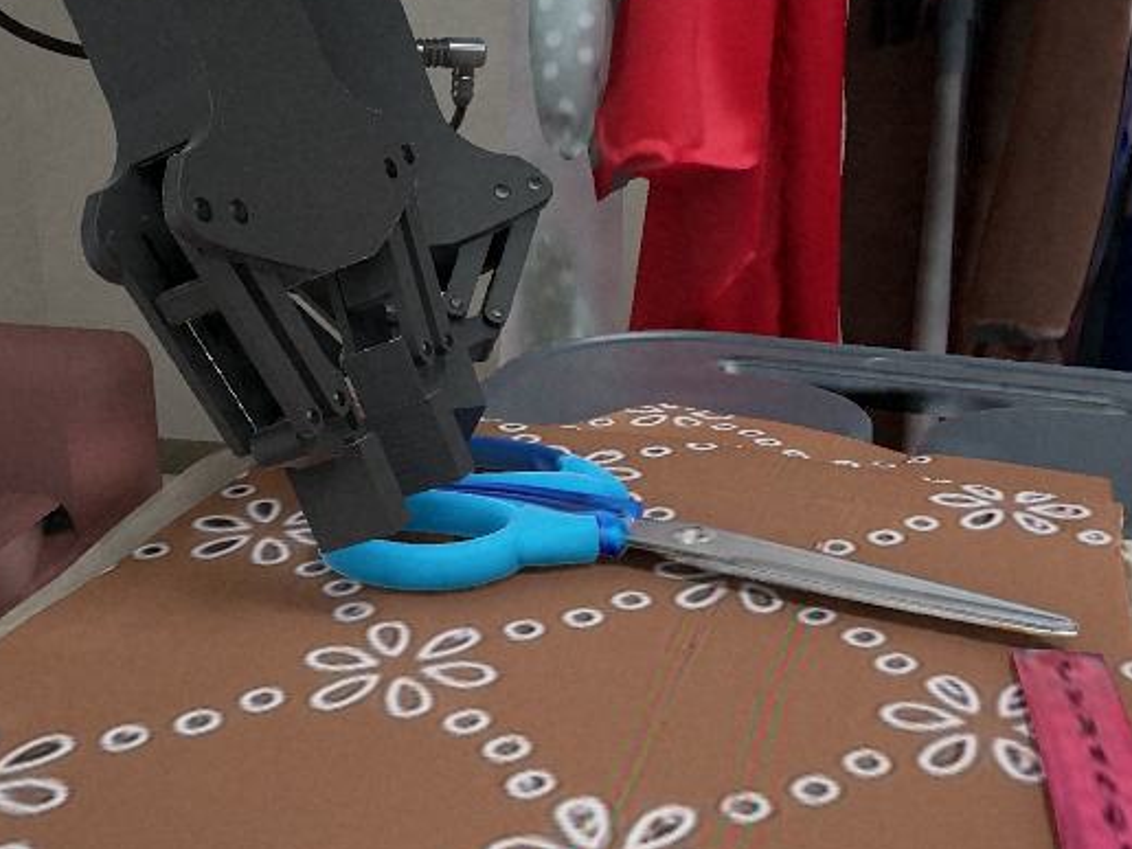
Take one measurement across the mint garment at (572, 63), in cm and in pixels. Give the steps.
Actual size ≈ 3.5 cm
Edge pixels: (531, 63), (601, 63)
Apparent size = 601 - 531 = 70 px
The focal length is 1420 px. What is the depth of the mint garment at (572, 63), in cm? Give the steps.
Distance = focal length × actual size / apparent size = 1420 × 3.5 / 70 = 71.0 cm
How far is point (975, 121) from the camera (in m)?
0.94
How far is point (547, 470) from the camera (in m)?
0.36
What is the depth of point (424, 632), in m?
0.29
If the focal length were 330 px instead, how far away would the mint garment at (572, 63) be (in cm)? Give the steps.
Distance = focal length × actual size / apparent size = 330 × 3.5 / 70 = 16.5 cm
